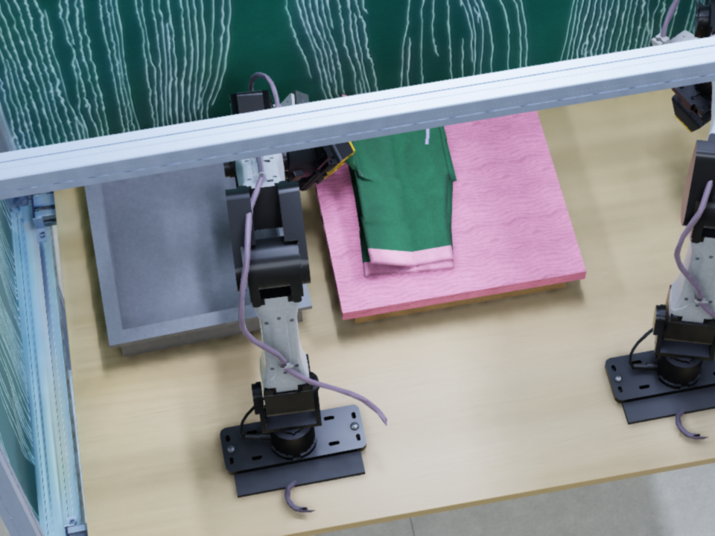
Query: Estimate how far the board at <509, 164> lies from the spot at pixel <395, 327> in the physical scene. Report lengths in feet. Answer in JSON.
Result: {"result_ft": 1}
Query: If I drew a straight line from the spot at pixel <545, 314> to the spot at pixel <368, 369>, how long would it be? Report lengths in feet. Answer in JSON.
Result: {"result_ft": 1}
Query: Estimate depth: the spot at pixel <468, 410>. Report lengths in feet. Answer in JSON.
Result: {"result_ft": 8}
